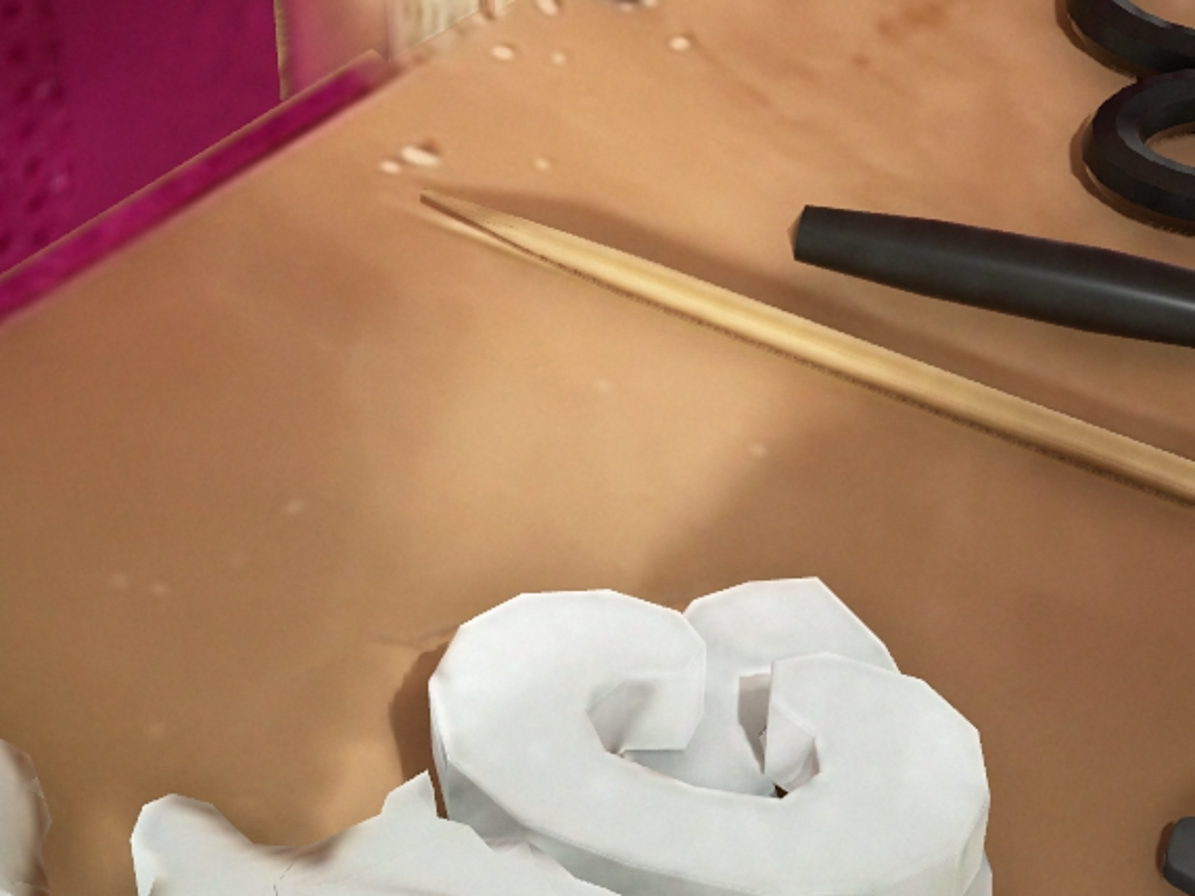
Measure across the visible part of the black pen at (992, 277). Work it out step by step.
Real size ≈ 1.1 cm
Endpoints: (986, 310), (1002, 230)
Size in the image = √((1002 − 986)² + (310 − 230)²) = 82 px
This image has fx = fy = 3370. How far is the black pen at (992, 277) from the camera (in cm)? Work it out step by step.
Distance = focal length × real size ÷ size in the image = 3370 × 1.1 ÷ 82 = 45.2 cm
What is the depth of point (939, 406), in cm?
44.9
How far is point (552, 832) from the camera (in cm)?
36.9
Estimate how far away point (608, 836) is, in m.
0.37
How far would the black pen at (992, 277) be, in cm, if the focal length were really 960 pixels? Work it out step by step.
Distance = focal length × real size ÷ size in the image = 960 × 1.1 ÷ 82 = 12.9 cm
